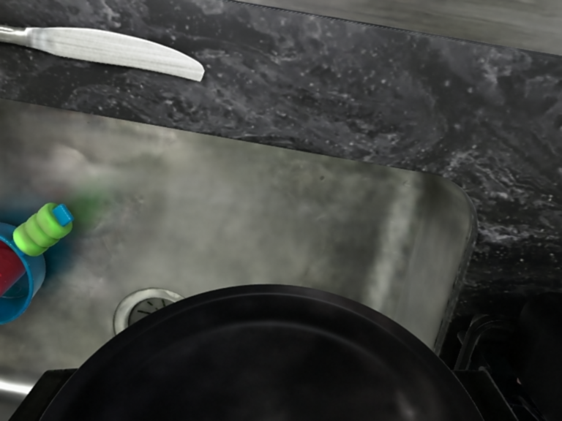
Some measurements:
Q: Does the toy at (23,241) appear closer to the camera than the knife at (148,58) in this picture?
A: No.
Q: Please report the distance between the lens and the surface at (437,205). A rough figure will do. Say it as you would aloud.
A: Thirty-seven centimetres.
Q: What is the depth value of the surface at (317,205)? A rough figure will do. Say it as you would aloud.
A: Forty-four centimetres.
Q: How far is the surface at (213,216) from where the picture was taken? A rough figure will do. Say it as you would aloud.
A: Forty-six centimetres.
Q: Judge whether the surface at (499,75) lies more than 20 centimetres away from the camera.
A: Yes.
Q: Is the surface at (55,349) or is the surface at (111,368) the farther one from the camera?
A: The surface at (55,349).
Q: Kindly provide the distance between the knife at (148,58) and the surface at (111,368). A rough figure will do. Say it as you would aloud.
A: Twenty-three centimetres.
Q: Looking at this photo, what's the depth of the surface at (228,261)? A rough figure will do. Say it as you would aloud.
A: Forty-seven centimetres.
